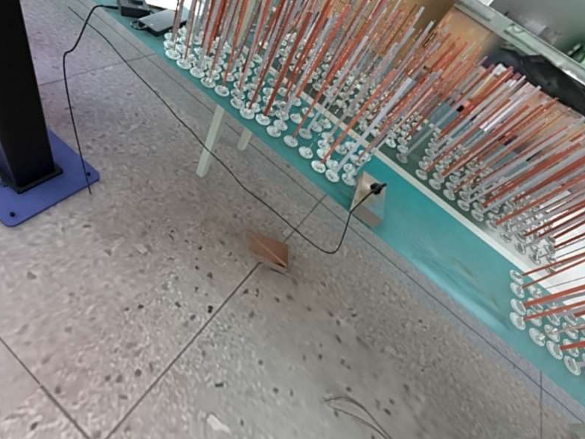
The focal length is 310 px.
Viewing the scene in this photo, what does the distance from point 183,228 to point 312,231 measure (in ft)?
2.33

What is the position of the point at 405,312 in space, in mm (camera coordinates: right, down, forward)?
(551, 481, 1732)

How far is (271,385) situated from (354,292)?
0.64 m

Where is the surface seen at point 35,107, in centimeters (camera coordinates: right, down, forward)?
(-89.1, -38.4, 93.8)

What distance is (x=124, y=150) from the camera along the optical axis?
57.46 inches

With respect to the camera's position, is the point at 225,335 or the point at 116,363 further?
the point at 225,335

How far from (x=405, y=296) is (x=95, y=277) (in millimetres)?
1522

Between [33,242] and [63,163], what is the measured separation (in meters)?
0.40

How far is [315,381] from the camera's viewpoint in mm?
1298

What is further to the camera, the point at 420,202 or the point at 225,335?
the point at 225,335

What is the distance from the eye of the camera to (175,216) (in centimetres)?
139.7

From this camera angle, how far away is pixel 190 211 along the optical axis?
1.45 meters

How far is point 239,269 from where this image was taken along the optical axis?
4.612 ft

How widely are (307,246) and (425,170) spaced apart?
30.01 inches

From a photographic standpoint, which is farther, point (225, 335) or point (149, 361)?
point (225, 335)

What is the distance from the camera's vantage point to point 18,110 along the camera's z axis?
89.1 cm

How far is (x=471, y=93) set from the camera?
2.936 feet

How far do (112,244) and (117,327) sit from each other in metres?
0.34

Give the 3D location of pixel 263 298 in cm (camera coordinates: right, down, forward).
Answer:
(-15.0, 35.4, 138.4)

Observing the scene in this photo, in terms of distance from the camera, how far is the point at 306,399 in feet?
4.07

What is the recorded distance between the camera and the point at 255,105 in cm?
87.1
